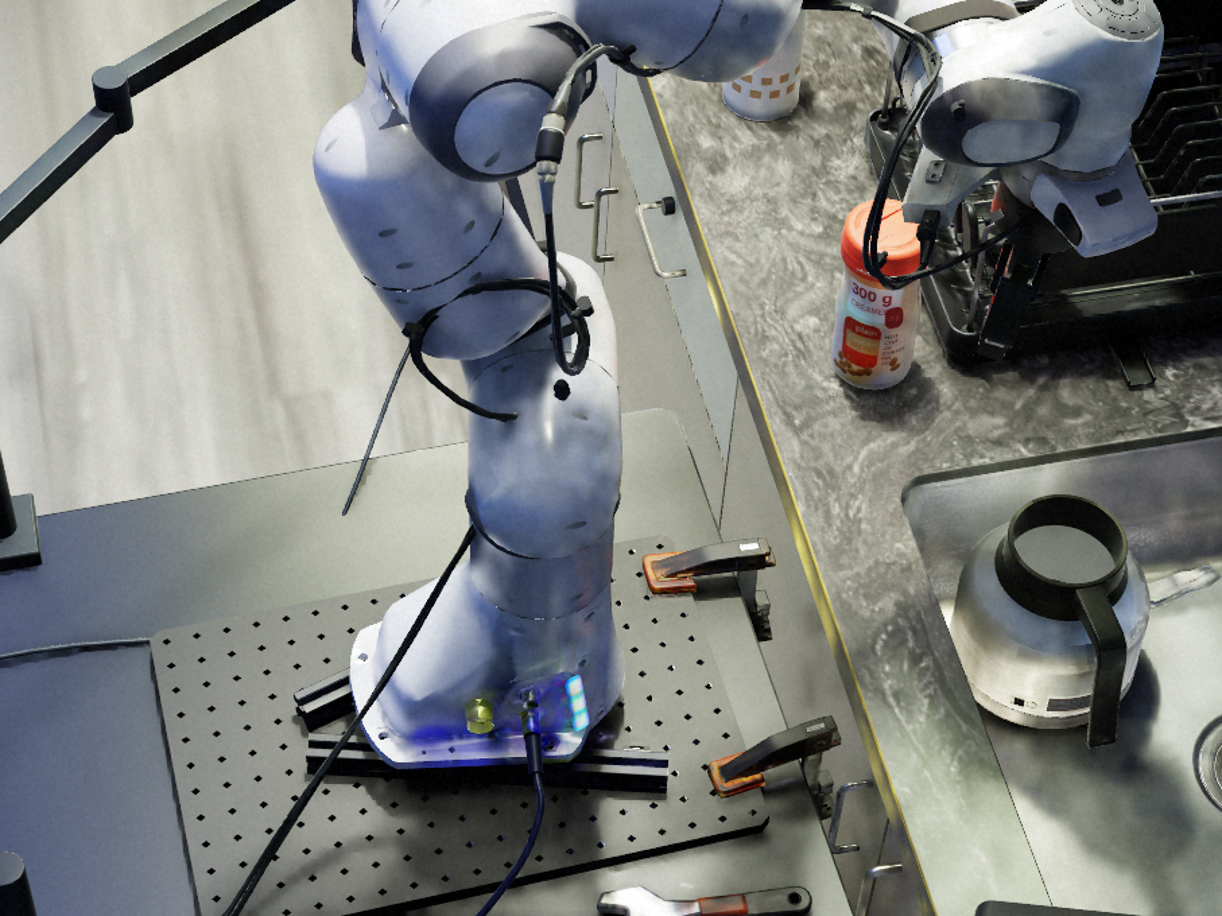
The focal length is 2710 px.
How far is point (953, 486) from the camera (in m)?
2.338
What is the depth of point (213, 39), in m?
2.263
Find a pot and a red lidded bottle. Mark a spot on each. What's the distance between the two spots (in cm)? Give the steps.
Pot: at (1025, 593), depth ≈ 224.4 cm
Red lidded bottle: at (862, 310), depth ≈ 230.5 cm
Difference across the image ≈ 27.1 cm
Depth difference = 230.5 − 224.4 = 6.1 cm
Straight-line distance = √(difference across the image² + depth difference²) = √(27.1² + 6.1²) = 27.8 cm
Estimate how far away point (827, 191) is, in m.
2.542
